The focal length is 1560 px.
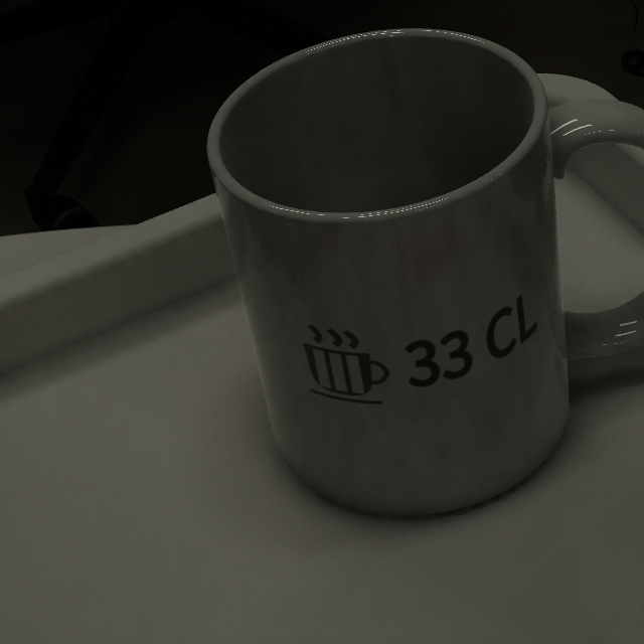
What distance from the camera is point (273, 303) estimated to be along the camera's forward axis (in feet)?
1.209

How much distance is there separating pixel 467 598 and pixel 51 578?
10.8 centimetres

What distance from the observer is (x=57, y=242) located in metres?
0.527

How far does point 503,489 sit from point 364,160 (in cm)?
9.5

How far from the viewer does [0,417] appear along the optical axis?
454 millimetres

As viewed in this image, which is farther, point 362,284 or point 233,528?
point 233,528

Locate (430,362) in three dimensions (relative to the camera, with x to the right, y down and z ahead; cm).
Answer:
(2.5, 1.0, 36.5)

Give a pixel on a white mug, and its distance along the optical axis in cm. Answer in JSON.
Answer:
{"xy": [415, 349], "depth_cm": 36.2}

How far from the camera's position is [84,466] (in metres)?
0.433

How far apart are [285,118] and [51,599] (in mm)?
137

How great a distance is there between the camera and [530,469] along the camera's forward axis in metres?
0.403

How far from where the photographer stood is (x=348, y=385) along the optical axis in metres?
0.372

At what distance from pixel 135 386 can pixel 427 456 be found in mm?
108

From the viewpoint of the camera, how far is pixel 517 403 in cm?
38.5

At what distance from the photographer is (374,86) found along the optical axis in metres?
0.407

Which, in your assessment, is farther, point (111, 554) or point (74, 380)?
point (74, 380)

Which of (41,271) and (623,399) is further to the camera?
(41,271)

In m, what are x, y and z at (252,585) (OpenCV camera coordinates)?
(-0.018, 0.066, 0.391)
